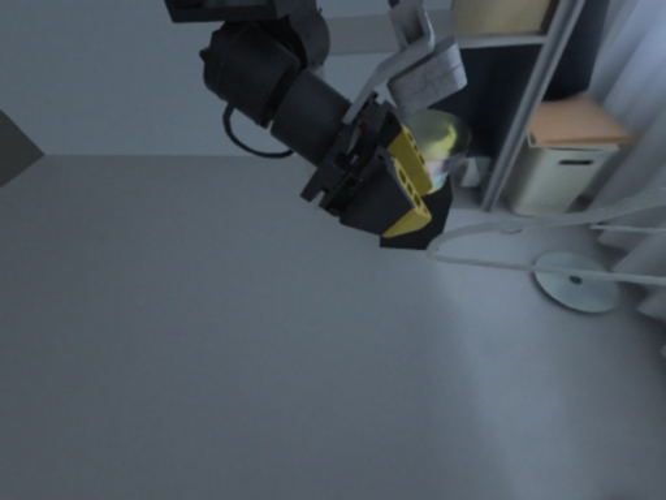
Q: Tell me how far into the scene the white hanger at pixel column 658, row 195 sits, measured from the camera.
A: It's roughly 24.6 centimetres from the lens.
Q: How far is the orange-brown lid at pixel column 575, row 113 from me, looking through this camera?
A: The depth is 123.6 centimetres.
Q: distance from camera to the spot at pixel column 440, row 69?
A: Its depth is about 16.2 centimetres.
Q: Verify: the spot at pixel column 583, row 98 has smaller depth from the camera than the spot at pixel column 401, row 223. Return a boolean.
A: False
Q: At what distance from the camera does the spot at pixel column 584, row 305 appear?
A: I'd estimate 105.0 centimetres.
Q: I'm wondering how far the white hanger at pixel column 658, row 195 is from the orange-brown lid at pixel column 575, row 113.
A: It comes to 136.2 centimetres.
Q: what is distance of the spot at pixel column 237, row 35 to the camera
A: Approximately 19.0 centimetres.
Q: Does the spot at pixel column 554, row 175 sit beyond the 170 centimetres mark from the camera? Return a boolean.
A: False
